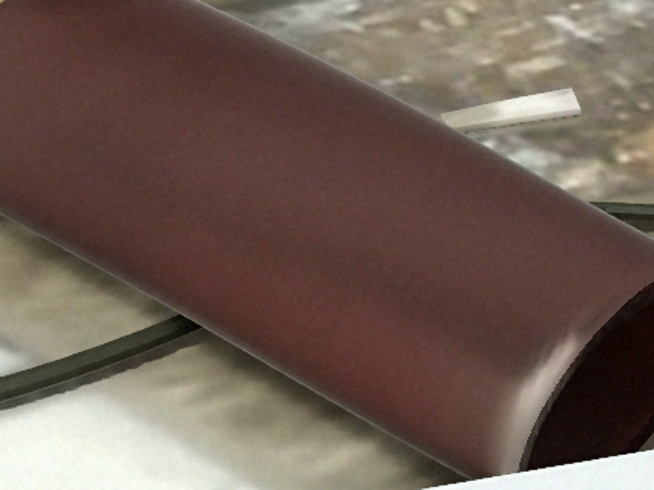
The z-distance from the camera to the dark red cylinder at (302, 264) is 11.0 inches.
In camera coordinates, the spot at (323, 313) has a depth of 10.9 inches.
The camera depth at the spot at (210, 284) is 11.2 inches.
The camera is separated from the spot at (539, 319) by 10.4 inches.
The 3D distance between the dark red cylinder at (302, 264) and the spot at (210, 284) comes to 0.5 inches.
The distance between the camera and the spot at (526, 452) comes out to 10.3 inches.
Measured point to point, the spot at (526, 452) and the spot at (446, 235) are 1.2 inches apart.
